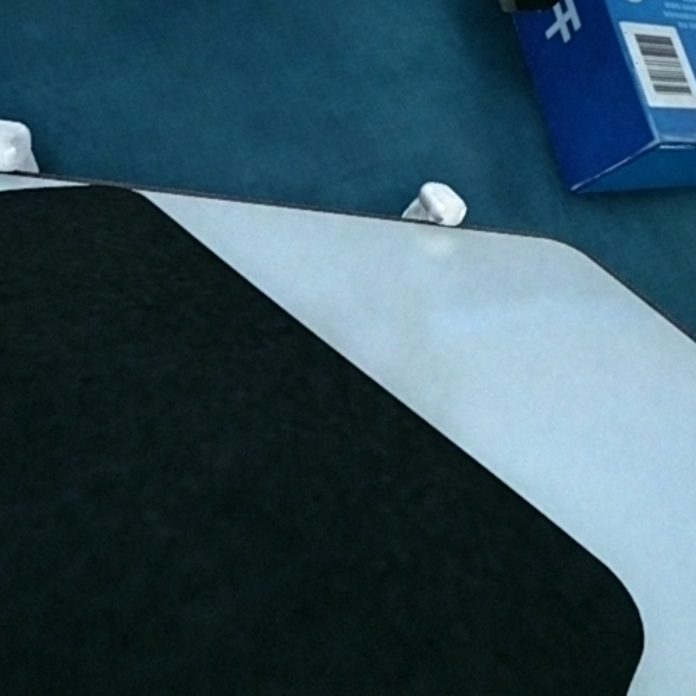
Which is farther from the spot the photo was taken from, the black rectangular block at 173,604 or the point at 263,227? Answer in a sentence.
The point at 263,227 is farther.
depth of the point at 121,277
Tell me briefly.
7.6 cm.
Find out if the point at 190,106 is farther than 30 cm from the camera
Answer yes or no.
no
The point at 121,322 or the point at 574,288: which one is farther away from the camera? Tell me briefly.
The point at 574,288.
